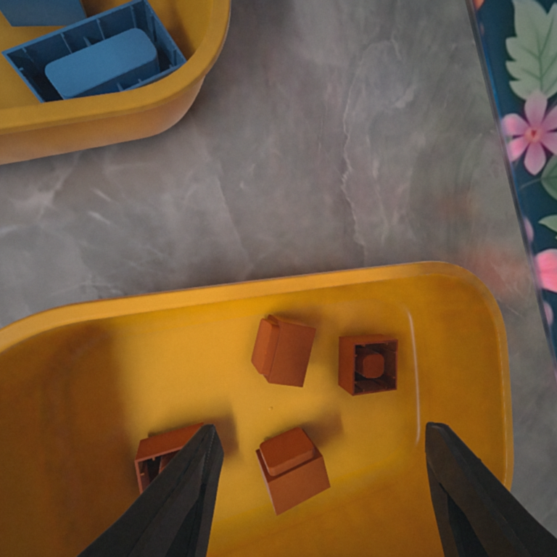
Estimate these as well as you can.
The estimated depth of the brown toy brick seen at [370, 362] from the camera is 194 millimetres.
Measured in the wrist cam image, the reddish-brown toy brick seen at [288, 458]'s vertical distance from the end effector's aim line is 77 millimetres down.
From the hand's current position, the brown toy brick seen at [370, 362] is to the right.
